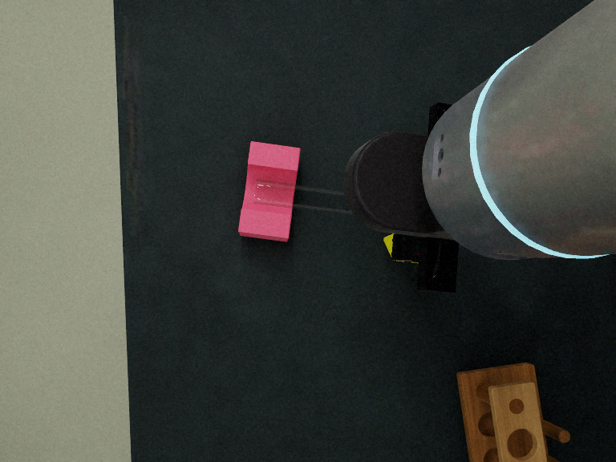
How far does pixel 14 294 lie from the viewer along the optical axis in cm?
127.6

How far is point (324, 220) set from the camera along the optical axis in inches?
22.44

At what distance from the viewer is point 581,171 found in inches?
8.42

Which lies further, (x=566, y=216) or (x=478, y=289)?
(x=478, y=289)

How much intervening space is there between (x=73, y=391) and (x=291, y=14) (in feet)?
3.171

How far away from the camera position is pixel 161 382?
0.548 metres

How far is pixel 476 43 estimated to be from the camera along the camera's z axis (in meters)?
0.594

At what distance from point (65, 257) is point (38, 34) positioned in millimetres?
473

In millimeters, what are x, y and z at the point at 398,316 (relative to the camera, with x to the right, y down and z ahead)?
(80, 76, 566)

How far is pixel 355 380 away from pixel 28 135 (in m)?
1.024

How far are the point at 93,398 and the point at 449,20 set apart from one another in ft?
3.353

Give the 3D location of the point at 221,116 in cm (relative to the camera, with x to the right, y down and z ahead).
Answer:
(-7.8, -10.3, 57.4)

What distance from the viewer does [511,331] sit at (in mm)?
570

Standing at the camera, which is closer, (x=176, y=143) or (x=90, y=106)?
(x=176, y=143)

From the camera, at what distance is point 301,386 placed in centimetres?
55.5

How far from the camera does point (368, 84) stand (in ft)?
1.917

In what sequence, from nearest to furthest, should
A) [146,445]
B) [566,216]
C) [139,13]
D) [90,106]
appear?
[566,216] → [146,445] → [139,13] → [90,106]
